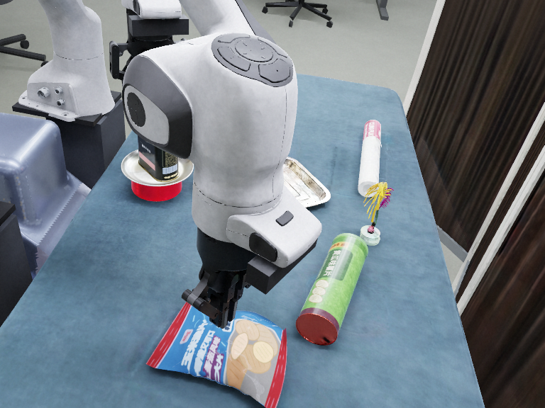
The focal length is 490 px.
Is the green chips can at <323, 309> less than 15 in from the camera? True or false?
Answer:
false
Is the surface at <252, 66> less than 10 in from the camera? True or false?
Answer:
false
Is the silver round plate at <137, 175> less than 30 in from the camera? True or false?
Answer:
false
